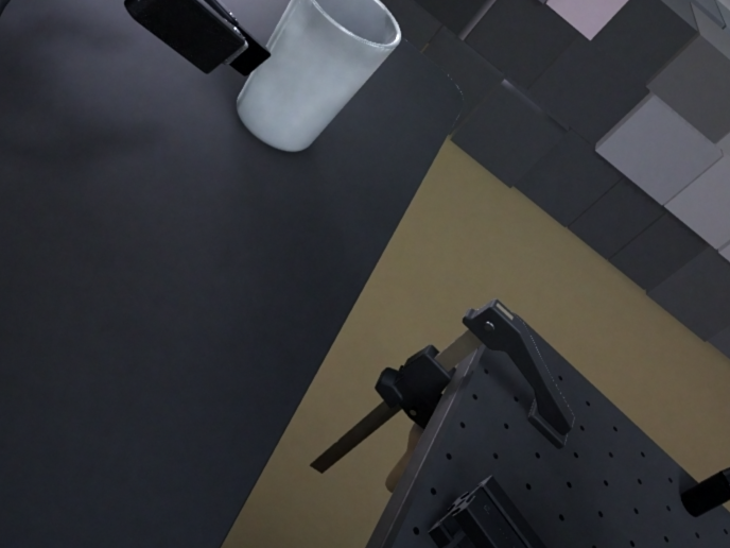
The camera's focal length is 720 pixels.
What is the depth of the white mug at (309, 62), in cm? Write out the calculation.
True size ≈ 7.6 cm
Edges: (269, 40), (358, 89)
Size in pixels = √((358 − 269)² + (89 − 40)²) = 102 px
Distance from the camera = focal length × true size ÷ size in pixels = 720 × 7.6 ÷ 102 = 53.6 cm
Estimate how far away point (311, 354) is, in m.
0.455
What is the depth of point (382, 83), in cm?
75.7
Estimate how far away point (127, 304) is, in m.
0.401
